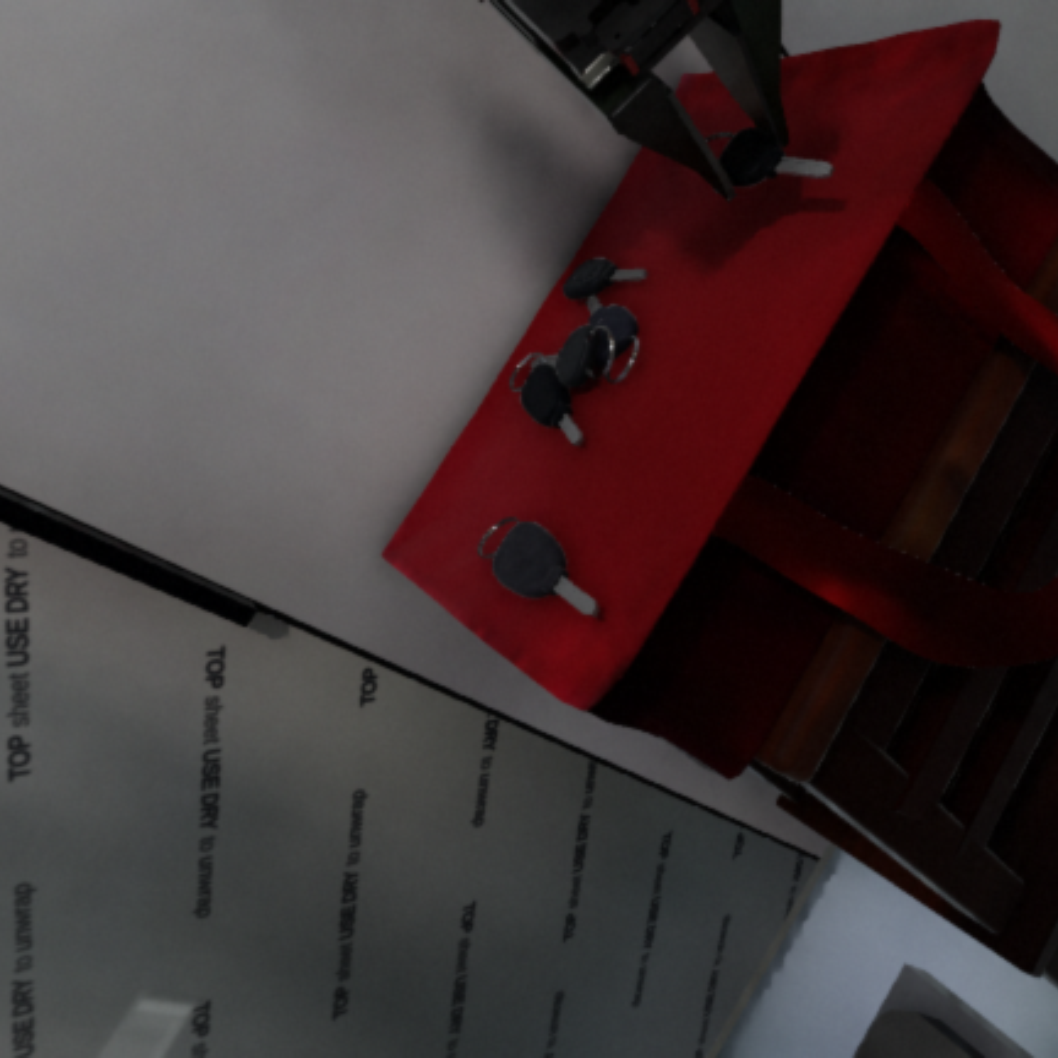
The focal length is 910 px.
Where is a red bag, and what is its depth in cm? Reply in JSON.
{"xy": [674, 515], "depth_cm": 35.0}
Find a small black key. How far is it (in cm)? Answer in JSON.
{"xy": [748, 145], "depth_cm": 37.8}
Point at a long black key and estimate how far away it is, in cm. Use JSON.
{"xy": [540, 385], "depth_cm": 44.7}
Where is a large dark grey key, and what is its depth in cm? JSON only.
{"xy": [535, 559], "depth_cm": 38.3}
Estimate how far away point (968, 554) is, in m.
0.422
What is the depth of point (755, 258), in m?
0.396
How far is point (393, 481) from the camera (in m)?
0.483
